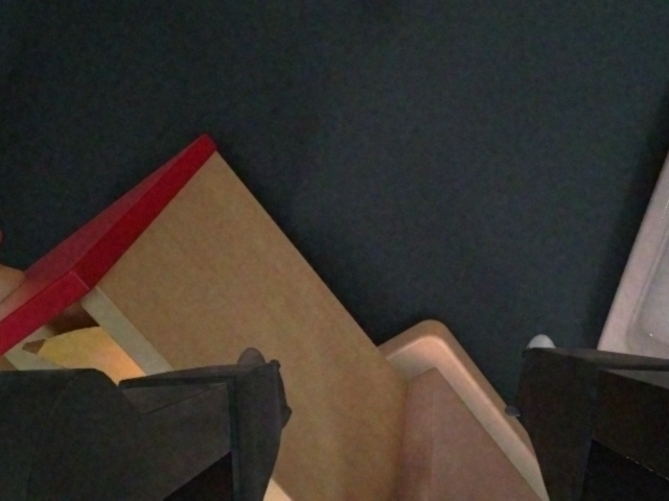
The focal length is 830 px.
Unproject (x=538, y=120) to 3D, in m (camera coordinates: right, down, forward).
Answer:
(0.058, -0.037, 0.234)

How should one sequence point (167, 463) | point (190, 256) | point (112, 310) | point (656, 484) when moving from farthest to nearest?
point (190, 256) > point (112, 310) > point (656, 484) > point (167, 463)

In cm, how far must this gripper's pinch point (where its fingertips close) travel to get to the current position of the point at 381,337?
13.9

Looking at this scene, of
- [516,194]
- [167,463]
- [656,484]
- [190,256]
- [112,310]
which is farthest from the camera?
[516,194]

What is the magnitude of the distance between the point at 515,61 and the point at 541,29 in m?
0.011

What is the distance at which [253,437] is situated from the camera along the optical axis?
0.373ft

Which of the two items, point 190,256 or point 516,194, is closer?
point 190,256

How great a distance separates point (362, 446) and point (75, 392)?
161 millimetres

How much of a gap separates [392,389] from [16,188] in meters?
0.134

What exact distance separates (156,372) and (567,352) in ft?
0.285

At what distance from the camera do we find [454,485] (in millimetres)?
220

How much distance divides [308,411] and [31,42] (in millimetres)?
136

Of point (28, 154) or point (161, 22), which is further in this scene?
point (28, 154)

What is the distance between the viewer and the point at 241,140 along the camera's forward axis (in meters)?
0.249

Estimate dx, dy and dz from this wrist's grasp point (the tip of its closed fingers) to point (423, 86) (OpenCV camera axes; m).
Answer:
(0.015, -0.069, 0.102)

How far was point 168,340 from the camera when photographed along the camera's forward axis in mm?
172

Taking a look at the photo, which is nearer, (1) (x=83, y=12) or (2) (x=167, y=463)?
(2) (x=167, y=463)

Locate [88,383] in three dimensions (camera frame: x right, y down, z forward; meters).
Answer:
(-0.019, 0.010, 0.065)

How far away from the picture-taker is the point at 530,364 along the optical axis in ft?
0.407

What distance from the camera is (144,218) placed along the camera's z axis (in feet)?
0.612

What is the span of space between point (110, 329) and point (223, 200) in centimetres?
6.8

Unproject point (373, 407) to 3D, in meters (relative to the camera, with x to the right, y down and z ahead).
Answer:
(0.011, 0.044, 0.234)

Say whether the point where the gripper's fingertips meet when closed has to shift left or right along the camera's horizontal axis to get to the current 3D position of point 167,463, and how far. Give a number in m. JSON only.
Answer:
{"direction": "left", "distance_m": 0.027}

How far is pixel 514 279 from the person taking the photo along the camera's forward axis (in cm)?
25.6

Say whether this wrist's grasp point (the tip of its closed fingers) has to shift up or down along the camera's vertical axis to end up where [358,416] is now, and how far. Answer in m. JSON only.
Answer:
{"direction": "down", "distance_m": 0.022}

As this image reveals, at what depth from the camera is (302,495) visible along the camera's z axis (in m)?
0.182

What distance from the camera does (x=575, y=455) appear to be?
4.16 inches
